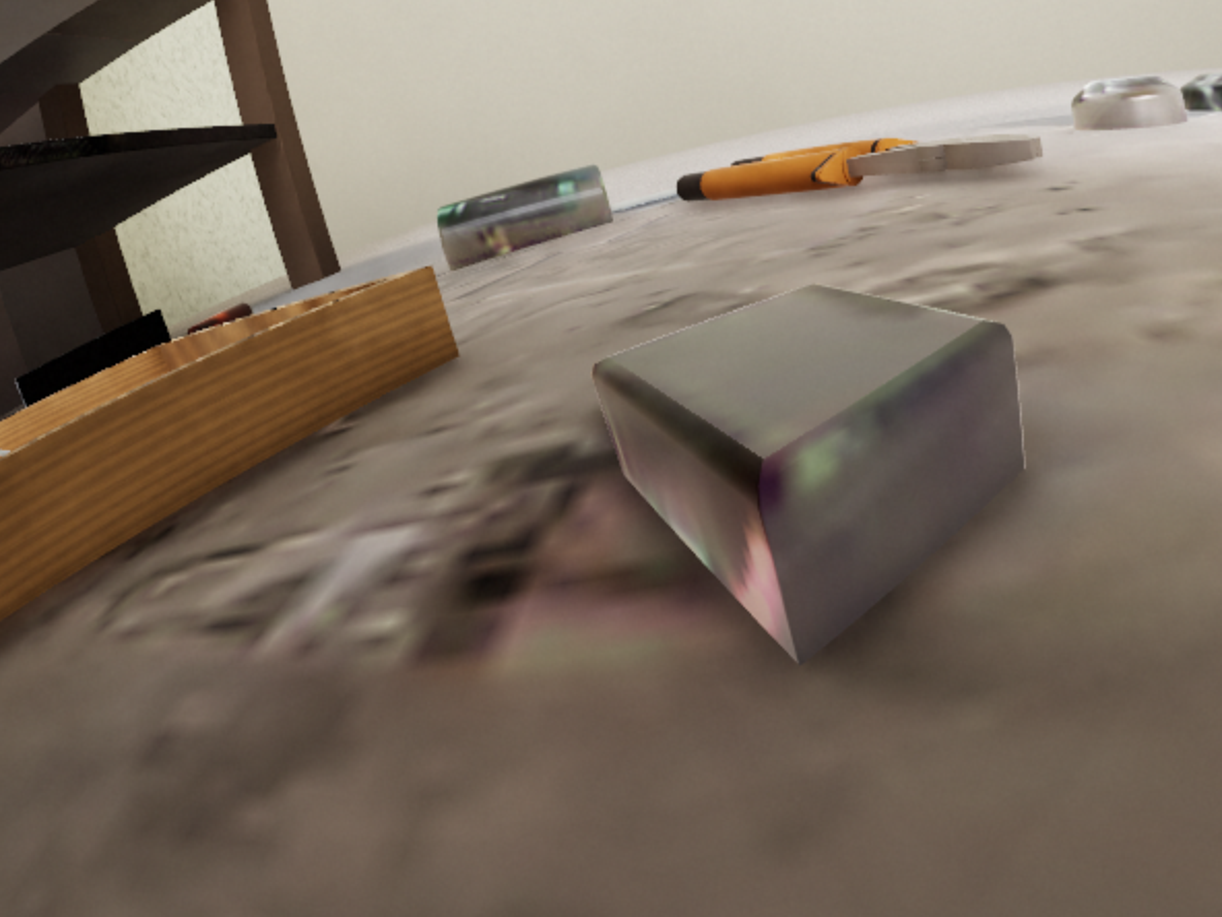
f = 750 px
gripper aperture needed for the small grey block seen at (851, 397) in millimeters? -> I'd put it at 35 millimeters.
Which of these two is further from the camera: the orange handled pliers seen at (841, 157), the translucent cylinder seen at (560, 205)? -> The translucent cylinder is the more distant one.
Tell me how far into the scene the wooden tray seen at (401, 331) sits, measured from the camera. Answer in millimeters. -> Roughly 172 millimeters.
